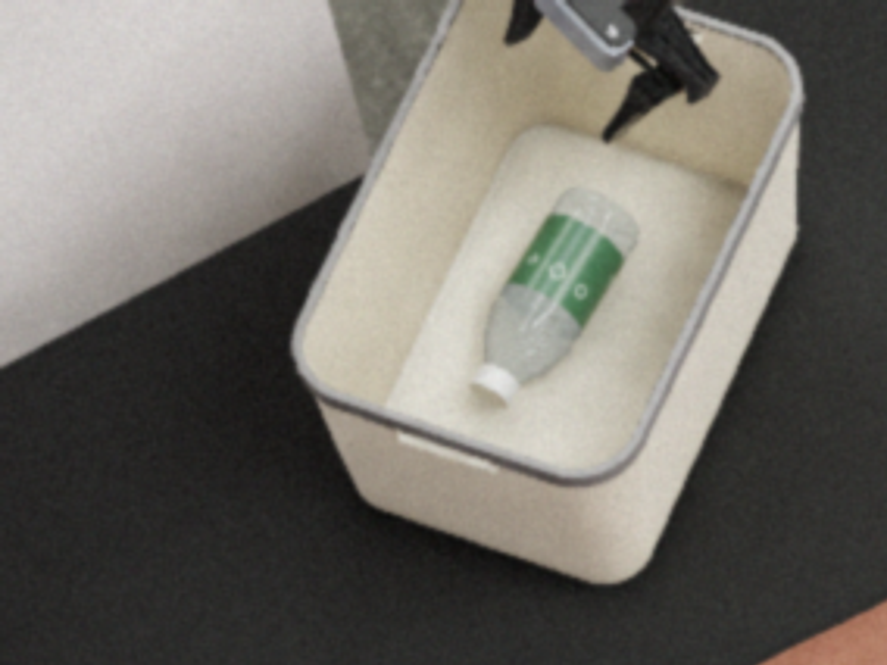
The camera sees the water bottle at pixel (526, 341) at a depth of 16 ft.
